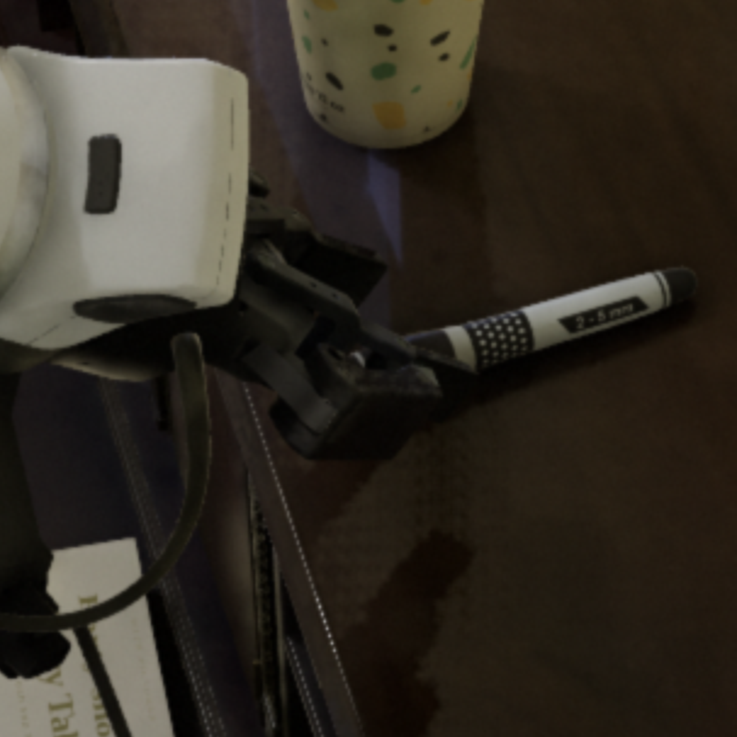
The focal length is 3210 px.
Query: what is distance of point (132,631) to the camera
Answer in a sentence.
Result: Seen from the camera, point (132,631) lies at a depth of 1302 mm.
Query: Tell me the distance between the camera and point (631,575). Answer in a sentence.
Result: In this image, the depth of point (631,575) is roughly 1025 mm.
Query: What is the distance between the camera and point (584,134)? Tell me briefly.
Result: The depth at point (584,134) is 1159 mm.
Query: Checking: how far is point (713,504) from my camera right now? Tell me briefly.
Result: Point (713,504) lies at roughly 1044 mm from the camera.
